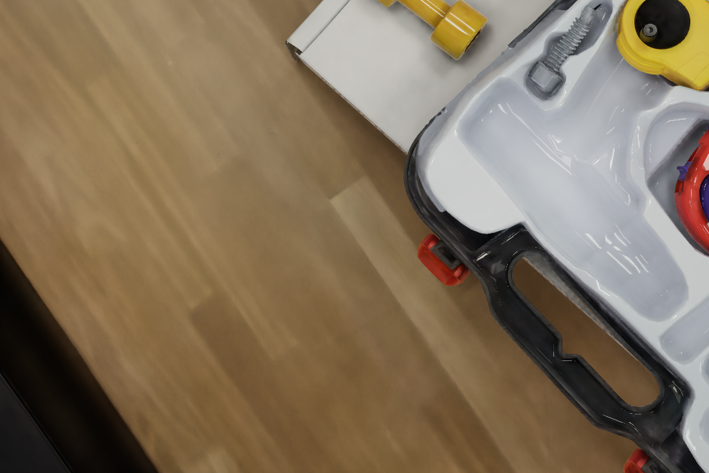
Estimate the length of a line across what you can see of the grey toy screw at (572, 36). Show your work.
True span ≈ 5.2 cm
Opposite edges: (539, 86), (592, 7)
Span in the image = √((592 - 539)² + (86 - 7)²) = 95 px
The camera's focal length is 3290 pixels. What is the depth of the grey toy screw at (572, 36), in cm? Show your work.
Depth = focal length · true span / span in the image = 3290 · 5.2 / 95 = 180.1 cm
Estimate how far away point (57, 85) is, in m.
1.959
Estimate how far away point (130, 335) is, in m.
1.948
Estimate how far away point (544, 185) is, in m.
1.813
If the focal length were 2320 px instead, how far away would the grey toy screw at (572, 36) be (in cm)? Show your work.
Depth = focal length · true span / span in the image = 2320 · 5.2 / 95 = 127.0 cm
